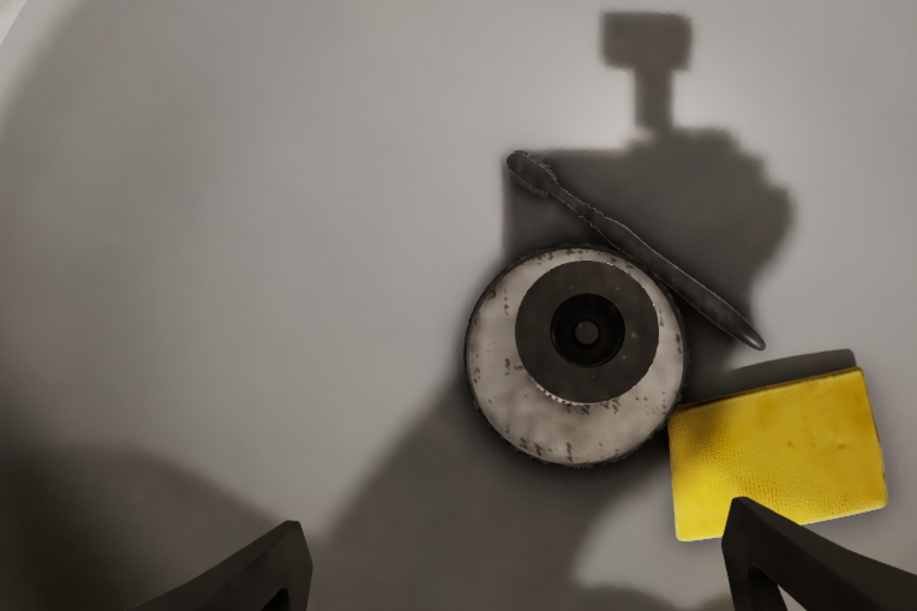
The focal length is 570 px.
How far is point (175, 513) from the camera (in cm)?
23.0
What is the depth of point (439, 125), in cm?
32.4
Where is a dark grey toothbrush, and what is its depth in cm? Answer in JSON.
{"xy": [705, 301], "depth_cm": 31.9}
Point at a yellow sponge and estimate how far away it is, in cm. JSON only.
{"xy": [831, 444], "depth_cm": 25.9}
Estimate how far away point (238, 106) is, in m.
0.26
